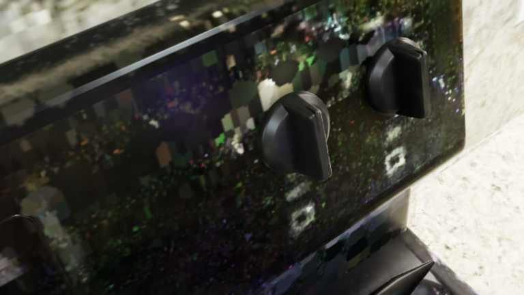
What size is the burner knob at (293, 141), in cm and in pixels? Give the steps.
Actual span ≈ 4.2 cm
Endpoints: (292, 92), (295, 172)
Apparent span = √((295 - 292)² + (172 - 92)²) = 80 px
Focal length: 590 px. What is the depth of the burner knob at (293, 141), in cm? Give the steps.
Distance = focal length · actual span / apparent span = 590 · 4.2 / 80 = 31.0 cm
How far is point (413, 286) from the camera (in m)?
0.47
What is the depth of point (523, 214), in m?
0.60
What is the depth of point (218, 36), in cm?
26.0
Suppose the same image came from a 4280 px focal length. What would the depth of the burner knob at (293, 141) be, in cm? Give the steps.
Distance = focal length · actual span / apparent span = 4280 · 4.2 / 80 = 224.7 cm
